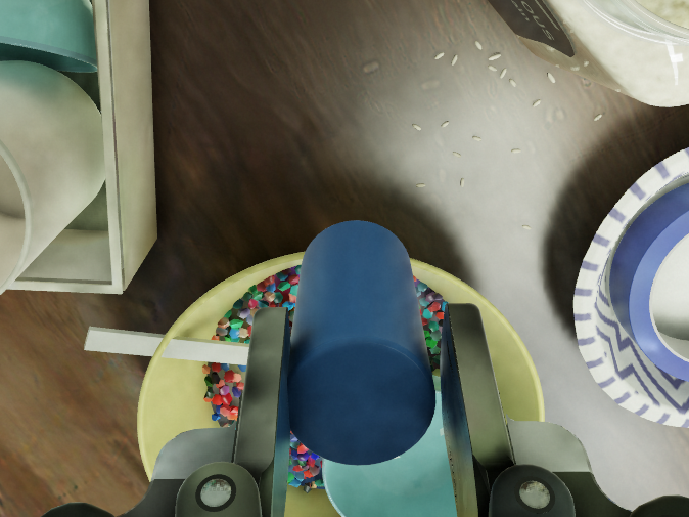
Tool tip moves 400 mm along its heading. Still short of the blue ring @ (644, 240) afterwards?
No

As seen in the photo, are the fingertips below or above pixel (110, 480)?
Above

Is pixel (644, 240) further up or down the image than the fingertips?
Up

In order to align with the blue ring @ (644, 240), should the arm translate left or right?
Right

